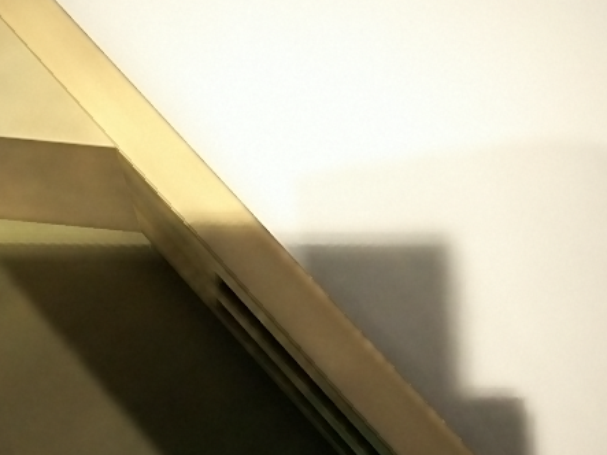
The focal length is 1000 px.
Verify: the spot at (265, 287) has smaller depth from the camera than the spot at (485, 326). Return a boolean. True
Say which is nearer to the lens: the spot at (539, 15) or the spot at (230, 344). spot at (230, 344)
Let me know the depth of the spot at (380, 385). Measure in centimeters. 14.4
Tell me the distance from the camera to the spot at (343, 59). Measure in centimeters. 21.8
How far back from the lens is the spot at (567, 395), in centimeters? 20.1
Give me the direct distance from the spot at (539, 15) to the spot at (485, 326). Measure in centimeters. 7.2
